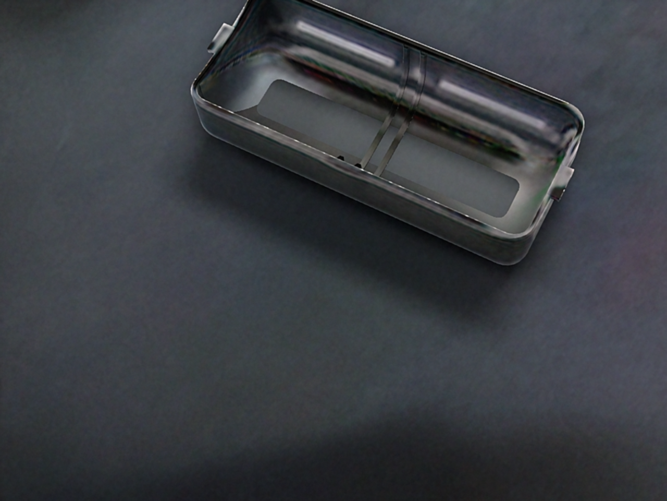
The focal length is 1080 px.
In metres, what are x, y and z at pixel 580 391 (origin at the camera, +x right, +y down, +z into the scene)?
(0.069, 0.039, 0.301)

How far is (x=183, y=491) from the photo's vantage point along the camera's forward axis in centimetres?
29.7

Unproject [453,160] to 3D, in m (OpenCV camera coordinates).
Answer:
(0.036, -0.027, 0.329)

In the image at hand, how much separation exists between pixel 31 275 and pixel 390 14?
142mm

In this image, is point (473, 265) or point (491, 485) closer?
point (491, 485)

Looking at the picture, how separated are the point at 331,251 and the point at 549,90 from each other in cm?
8.7

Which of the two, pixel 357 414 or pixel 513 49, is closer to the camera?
pixel 357 414

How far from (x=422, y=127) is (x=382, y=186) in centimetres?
4.2

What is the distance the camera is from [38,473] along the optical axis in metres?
0.301

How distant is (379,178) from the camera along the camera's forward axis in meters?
0.300

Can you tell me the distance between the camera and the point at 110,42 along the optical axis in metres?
0.357

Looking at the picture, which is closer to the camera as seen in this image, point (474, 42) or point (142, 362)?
point (142, 362)

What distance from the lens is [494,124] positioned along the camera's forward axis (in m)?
0.326

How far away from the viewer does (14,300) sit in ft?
1.057

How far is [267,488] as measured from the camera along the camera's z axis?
11.64 inches

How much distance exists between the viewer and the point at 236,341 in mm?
313

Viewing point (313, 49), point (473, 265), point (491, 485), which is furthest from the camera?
point (313, 49)

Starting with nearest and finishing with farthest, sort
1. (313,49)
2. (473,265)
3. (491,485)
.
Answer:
(491,485) < (473,265) < (313,49)

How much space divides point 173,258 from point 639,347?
0.138m

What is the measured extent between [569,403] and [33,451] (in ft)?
0.492

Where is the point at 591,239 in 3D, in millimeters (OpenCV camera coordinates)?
(76, -3, 319)

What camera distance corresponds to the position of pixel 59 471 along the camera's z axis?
301 millimetres

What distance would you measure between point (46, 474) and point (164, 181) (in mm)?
94
